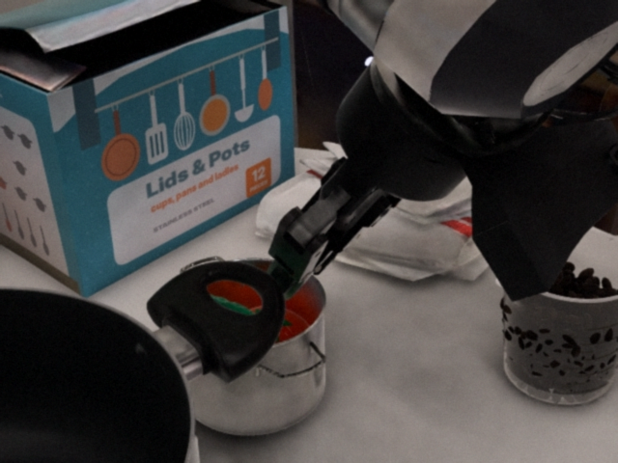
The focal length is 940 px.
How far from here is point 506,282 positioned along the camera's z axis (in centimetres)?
42.1

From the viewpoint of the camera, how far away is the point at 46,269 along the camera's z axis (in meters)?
0.707

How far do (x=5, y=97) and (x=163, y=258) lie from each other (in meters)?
0.173

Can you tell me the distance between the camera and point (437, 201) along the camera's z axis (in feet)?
2.284

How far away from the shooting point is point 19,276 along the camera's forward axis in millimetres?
710

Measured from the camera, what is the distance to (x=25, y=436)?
0.543m

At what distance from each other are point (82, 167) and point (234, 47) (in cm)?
15.3

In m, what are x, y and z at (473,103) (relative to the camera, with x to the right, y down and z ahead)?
(0.056, -0.043, 0.319)

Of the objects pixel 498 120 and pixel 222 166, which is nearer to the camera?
pixel 498 120

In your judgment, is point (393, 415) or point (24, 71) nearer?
point (393, 415)

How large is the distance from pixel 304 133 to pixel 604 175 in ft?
3.161

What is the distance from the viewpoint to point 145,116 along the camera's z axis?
2.176 ft

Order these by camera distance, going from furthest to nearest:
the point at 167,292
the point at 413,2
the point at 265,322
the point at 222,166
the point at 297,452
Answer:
the point at 222,166
the point at 297,452
the point at 167,292
the point at 265,322
the point at 413,2

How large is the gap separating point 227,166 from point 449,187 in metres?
0.309

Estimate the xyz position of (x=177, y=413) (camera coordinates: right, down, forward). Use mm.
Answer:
(-66, 91, 468)

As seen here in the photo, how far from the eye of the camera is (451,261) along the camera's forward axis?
679 mm

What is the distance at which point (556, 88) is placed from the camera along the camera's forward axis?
33.5 centimetres
